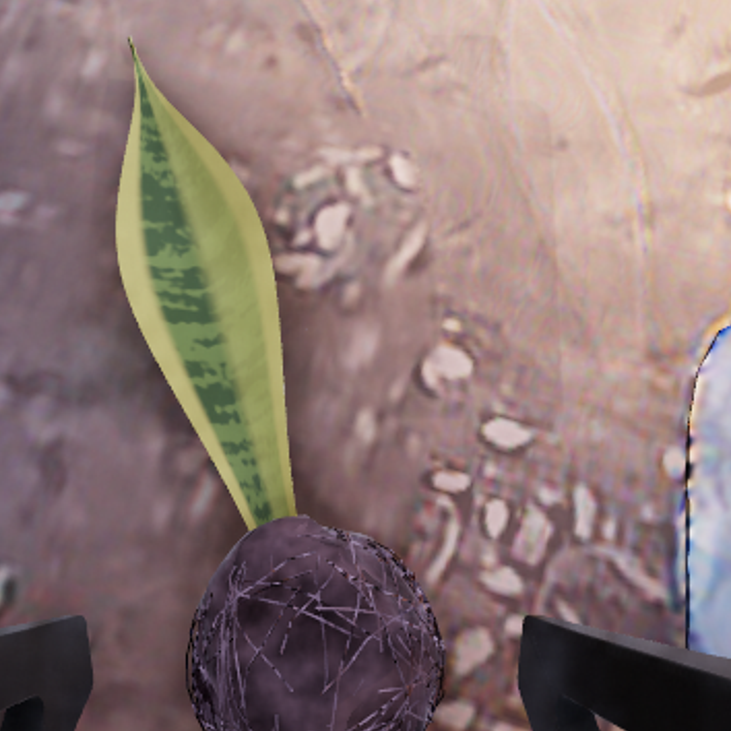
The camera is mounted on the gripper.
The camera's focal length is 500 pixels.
The range from the camera to the point at 217,358 is 11.9 cm.
The range from the camera to the point at 71,632 is 6.9 cm.
The range from the camera to the point at 56,688 is 6.3 cm.
The range from the camera to the point at 170,141 is 15.1 cm.
The range from the camera to the point at 267,436 is 10.4 cm.
The range from the camera to the point at 655,690 is 4.8 cm.
